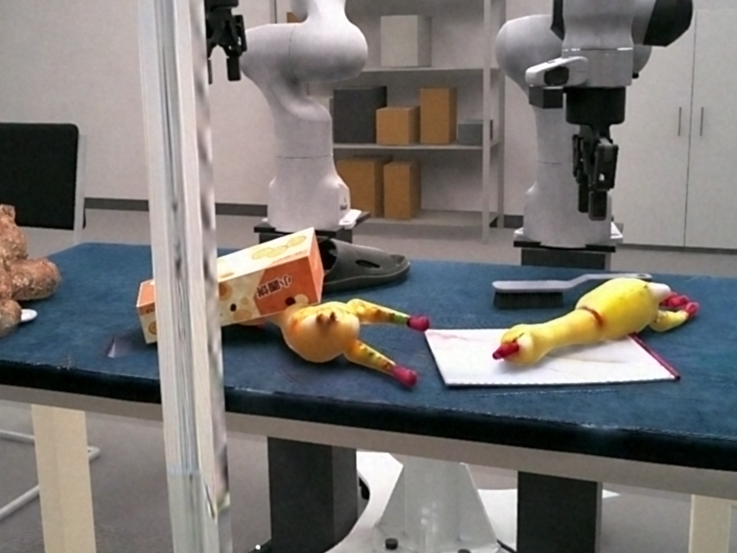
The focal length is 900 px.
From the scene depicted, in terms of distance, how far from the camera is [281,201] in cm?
170.9

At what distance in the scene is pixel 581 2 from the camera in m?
1.106

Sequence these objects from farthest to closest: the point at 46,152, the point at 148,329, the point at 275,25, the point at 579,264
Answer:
the point at 46,152
the point at 275,25
the point at 579,264
the point at 148,329

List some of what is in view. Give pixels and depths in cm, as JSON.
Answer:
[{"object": "sandal", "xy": [348, 273], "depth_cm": 129.0}, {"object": "yellow rubber chicken", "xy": [335, 334], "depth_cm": 98.2}, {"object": "snack box", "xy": [269, 287], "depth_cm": 106.5}, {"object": "white pouch", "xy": [470, 367], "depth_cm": 98.2}, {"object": "light grey brush", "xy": [520, 291], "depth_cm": 119.6}, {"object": "black chair", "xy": [19, 174], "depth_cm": 233.4}]

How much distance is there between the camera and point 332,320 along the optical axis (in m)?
0.982

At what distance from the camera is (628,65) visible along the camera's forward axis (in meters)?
1.129

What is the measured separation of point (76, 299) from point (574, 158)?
0.729 metres

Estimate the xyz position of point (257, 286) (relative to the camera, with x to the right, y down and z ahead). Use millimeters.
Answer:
(-131, 12, 1063)

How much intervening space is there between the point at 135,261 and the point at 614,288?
0.808 metres

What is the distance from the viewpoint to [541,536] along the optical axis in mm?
1685

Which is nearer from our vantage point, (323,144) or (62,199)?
(323,144)

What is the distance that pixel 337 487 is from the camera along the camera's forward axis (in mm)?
1830

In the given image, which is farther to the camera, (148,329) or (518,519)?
(518,519)

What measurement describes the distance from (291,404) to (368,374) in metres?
0.098

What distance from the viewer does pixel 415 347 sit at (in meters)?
1.070

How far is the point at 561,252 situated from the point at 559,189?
10.7 centimetres

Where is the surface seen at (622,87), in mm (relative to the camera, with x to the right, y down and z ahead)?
(323, -241, 1149)

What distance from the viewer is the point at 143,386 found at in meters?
0.978
